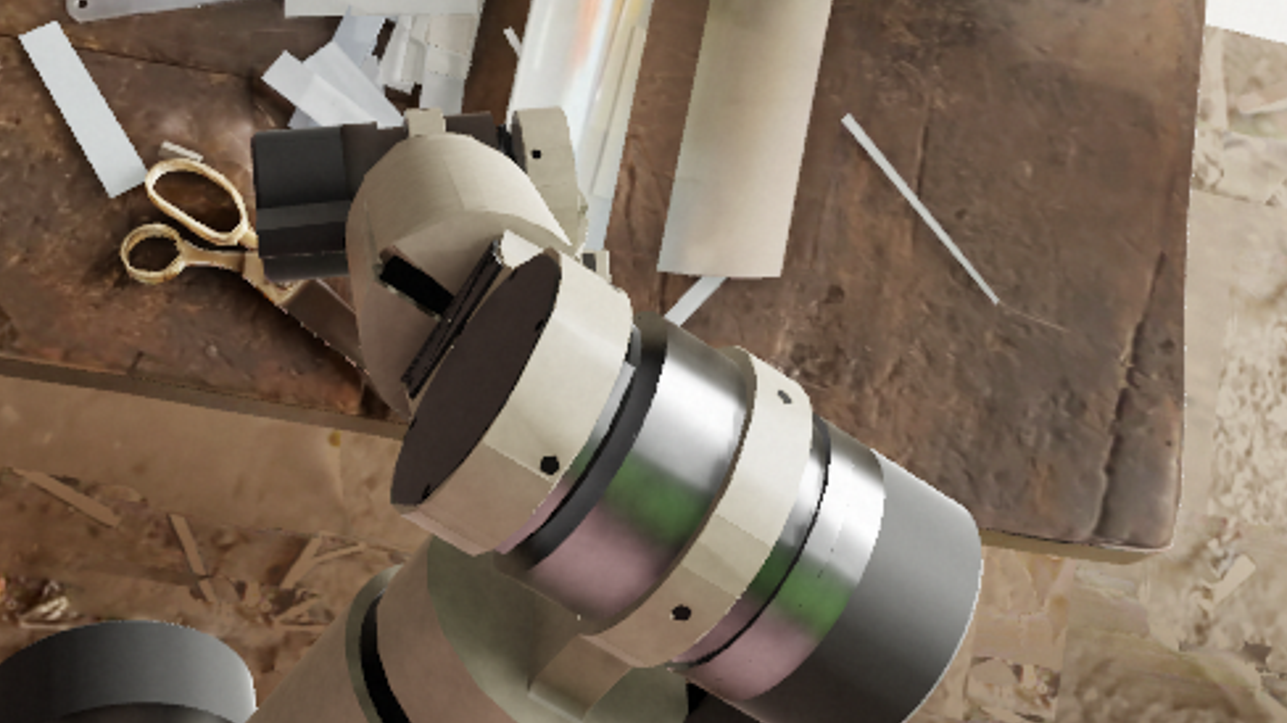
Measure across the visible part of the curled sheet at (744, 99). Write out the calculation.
Actual size ≈ 7.4 cm
Edges: (691, 90), (809, 112)
Apparent size = sqrt((809 - 691)^2 + (112 - 90)^2) = 120 px
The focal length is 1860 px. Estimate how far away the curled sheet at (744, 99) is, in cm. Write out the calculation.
Depth = focal length * actual size / apparent size = 1860 * 7.4 / 120 = 114.7 cm
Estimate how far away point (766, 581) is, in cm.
45.6
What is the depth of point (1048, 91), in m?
1.141
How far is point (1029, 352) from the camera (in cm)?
108.7
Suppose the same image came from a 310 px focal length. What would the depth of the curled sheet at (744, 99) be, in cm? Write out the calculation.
Depth = focal length * actual size / apparent size = 310 * 7.4 / 120 = 19.1 cm
